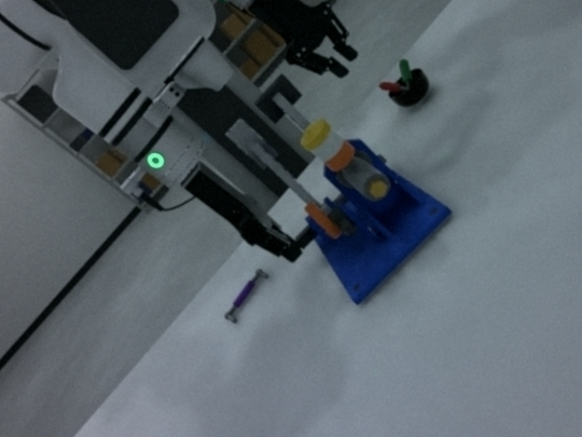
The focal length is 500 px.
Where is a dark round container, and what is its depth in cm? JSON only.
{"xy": [421, 80], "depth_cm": 59.8}
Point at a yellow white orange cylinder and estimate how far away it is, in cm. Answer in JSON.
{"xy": [327, 137], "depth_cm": 41.4}
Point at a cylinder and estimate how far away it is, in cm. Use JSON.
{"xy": [358, 173], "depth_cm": 42.4}
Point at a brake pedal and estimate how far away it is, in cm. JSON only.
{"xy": [274, 98], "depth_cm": 50.9}
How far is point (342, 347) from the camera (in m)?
0.422
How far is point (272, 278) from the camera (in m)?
0.598
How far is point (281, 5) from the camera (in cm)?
59.6
